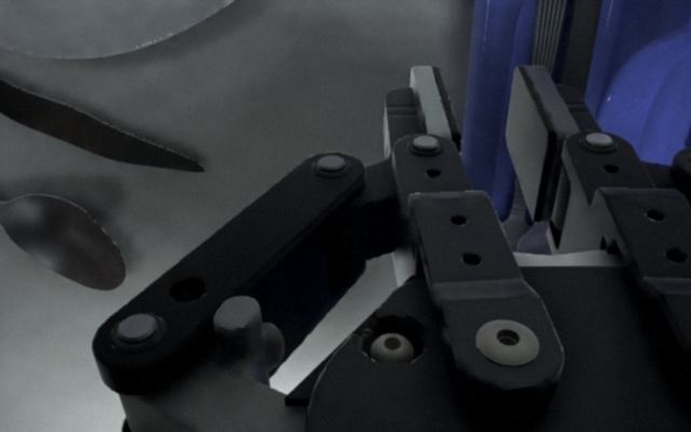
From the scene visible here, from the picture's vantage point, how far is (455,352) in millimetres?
73

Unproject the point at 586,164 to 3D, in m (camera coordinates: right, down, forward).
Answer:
(0.044, -0.009, 0.120)

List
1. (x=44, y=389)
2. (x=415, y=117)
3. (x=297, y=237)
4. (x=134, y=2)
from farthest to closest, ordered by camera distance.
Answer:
(x=44, y=389)
(x=134, y=2)
(x=415, y=117)
(x=297, y=237)

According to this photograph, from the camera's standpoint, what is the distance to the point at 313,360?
365 millimetres

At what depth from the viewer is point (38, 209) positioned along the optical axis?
293mm

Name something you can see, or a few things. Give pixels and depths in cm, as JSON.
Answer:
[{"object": "black handled spoon", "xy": [78, 243], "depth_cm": 30.2}, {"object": "butter knife", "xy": [92, 133], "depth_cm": 27.0}]

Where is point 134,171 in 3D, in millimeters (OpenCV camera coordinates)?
(-90, -19, 285)

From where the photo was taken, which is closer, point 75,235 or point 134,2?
point 134,2

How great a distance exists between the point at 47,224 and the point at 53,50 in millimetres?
112

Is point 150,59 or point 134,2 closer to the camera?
point 134,2

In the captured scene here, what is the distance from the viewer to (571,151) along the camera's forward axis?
0.12 meters

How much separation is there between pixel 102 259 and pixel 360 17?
158 millimetres

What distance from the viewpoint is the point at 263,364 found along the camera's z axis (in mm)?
95

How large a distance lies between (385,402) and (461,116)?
0.21 m

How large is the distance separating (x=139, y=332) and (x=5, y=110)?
21.4cm

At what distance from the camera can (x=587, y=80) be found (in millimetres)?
258

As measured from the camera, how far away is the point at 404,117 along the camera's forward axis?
0.15 metres

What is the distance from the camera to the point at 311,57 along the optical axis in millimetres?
257
